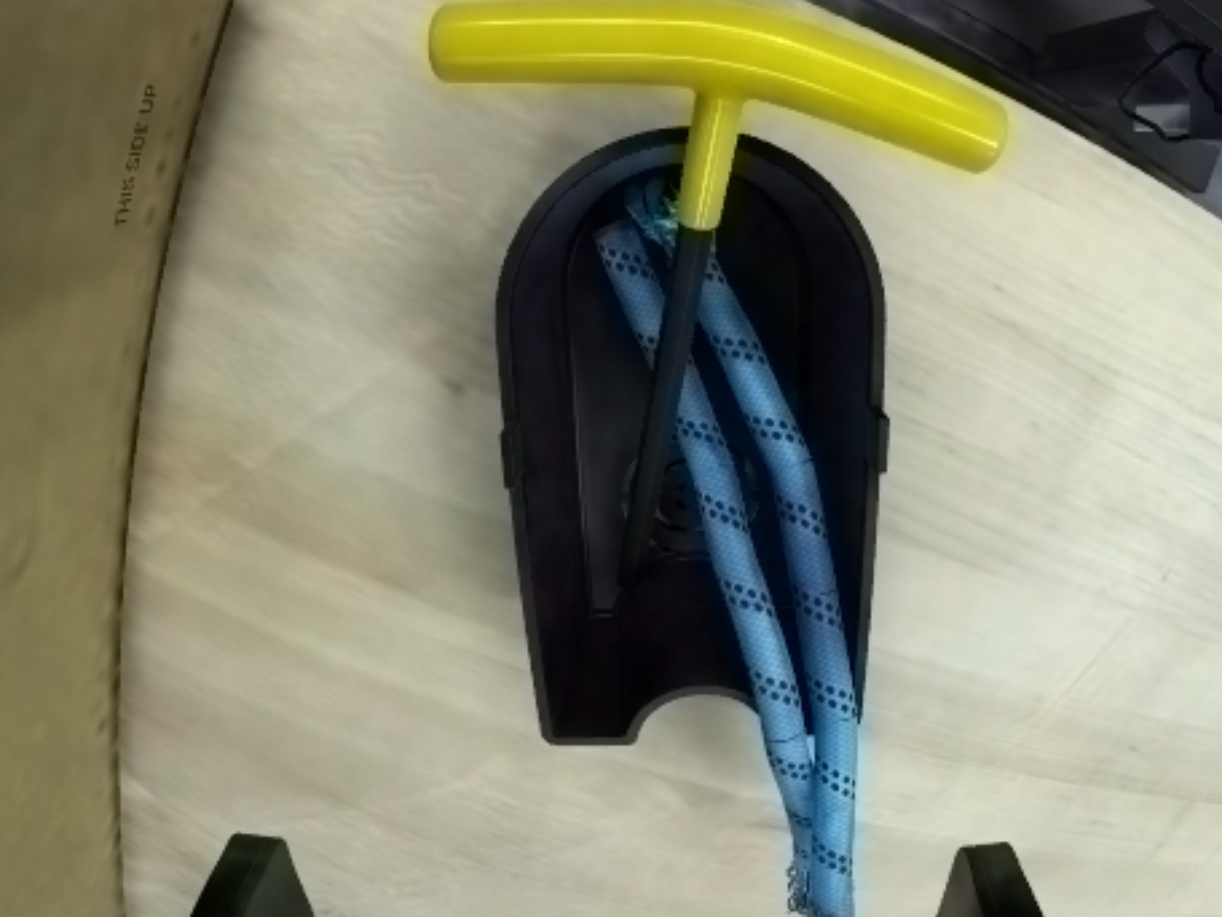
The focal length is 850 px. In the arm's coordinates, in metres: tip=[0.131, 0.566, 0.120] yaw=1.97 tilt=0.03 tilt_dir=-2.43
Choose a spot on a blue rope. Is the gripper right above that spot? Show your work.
Blue rope: at (738, 553)
Where the gripper would land: (640, 468)
Gap right in the image ≈ 0.028 m
Gap up in the image ≈ -0.017 m
Image right, in the arm's axes = (cos(yaw), sin(yaw)) = (cos(1.97), sin(1.97)) = (-0.389, 0.921)
Image up, in the arm's axes = (-sin(yaw), cos(yaw)) = (-0.921, -0.389)
Move = gap right × image right + gap up × image up = 0.028 × (-0.389, 0.921) + (-0.017) × (-0.921, -0.389) = (0.005, 0.032) m
New position = tip + move = (0.131, 0.566) + (0.005, 0.032) = (0.136, 0.598) m
Length of the move = √(0.005² + 0.032²) = 0.032 m
Lined up (within 0.02 m)? 0.032 ≥ 0.02, so no
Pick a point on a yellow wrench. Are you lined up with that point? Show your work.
Yellow wrench: at (620, 38)
Where the gripper would land: (640, 468)
Gap right in the image ≈ -0.003 m
Gap up in the image ≈ 0.113 m
Image right, in the arm's axes = (cos(yaw), sin(yaw)) = (cos(1.97), sin(1.97)) = (-0.389, 0.921)
Image up, in the arm's axes = (-sin(yaw), cos(yaw)) = (-0.921, -0.389)
Move = gap right × image right + gap up × image up = -0.003 × (-0.389, 0.921) + 0.113 × (-0.921, -0.389) = (-0.103, -0.047) m
New position = tip + move = (0.131, 0.566) + (-0.103, -0.047) = (0.028, 0.519) m
Length of the move = √((-0.103)² + (-0.047)²) = 0.113 m
Lined up (within 0.02 m)? 0.113 ≥ 0.02, so no
